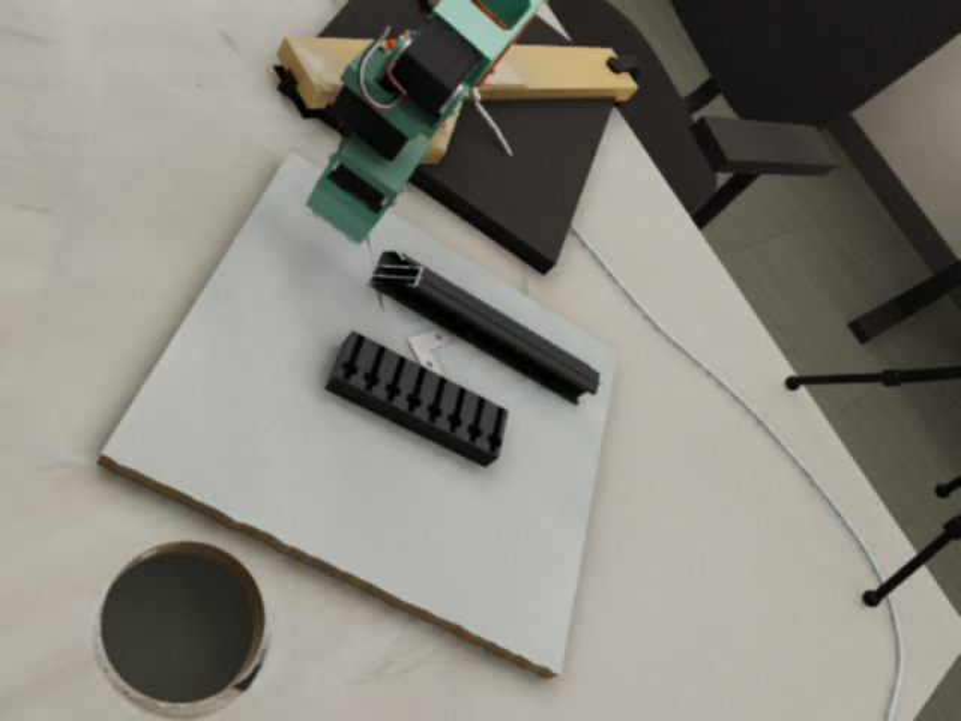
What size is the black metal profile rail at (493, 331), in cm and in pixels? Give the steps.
Actual size ≈ 17.8 cm
Edge pixels: (375, 263), (597, 392)
Size in pixels = √((597 - 375)² + (392 - 263)²) = 257 px
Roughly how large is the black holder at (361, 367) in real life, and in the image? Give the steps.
Actual size ≈ 11.9 cm
Edge pixels: (336, 358), (502, 441)
Size in pixels = √((502 - 336)² + (441 - 358)²) = 186 px
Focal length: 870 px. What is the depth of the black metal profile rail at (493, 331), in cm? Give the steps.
Distance = focal length × actual size / size in pixels = 870 × 17.8 / 257 = 60.3 cm
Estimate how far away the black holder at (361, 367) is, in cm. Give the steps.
Distance = focal length × actual size / size in pixels = 870 × 11.9 / 186 = 55.7 cm
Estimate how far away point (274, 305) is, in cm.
53.7
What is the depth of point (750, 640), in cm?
62.9
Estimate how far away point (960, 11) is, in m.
1.195
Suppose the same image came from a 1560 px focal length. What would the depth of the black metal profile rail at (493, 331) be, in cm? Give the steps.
Distance = focal length × actual size / size in pixels = 1560 × 17.8 / 257 = 108.0 cm
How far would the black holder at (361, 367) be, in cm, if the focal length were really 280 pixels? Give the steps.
Distance = focal length × actual size / size in pixels = 280 × 11.9 / 186 = 17.9 cm
